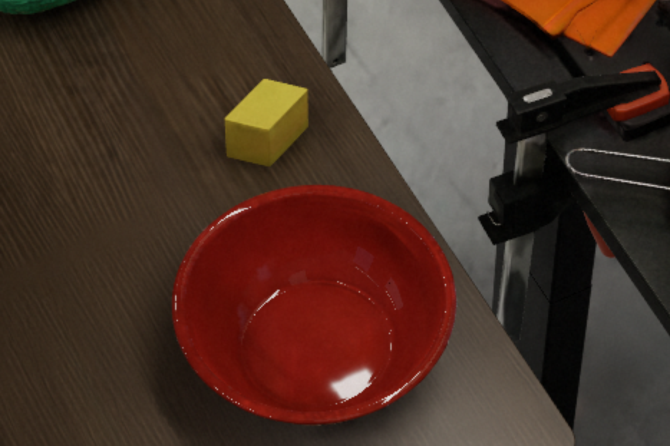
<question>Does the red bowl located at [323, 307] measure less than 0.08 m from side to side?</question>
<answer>no</answer>
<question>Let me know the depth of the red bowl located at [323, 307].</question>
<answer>1.38 m</answer>
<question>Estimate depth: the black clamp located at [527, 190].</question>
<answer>1.43 m</answer>
